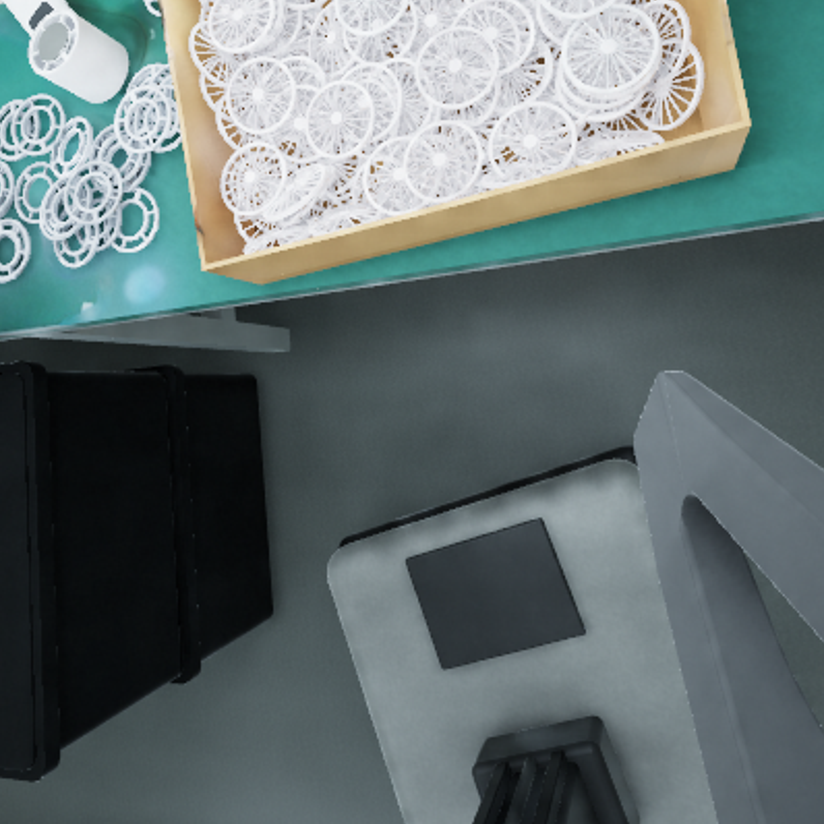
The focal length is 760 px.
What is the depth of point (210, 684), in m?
1.360
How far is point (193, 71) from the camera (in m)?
0.525
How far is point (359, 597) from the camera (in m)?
1.066
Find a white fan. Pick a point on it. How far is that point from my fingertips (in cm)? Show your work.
Where the fingertips would meet: pixel (302, 403), depth ≈ 9.9 cm
White fan: pixel (61, 46), depth ≈ 57.1 cm
Ahead = object depth − fingertip depth = 57.1 − 9.9 = 47.2 cm
Right of the fingertips ≈ -20.8 cm
Down from the fingertips ≈ -20.5 cm
Total distance = √(ahead² + right² + down²) = √(47.2² + (-20.8)² + (-20.5)²) = 55.5 cm
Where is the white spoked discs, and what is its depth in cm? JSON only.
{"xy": [371, 42], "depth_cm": 49.8}
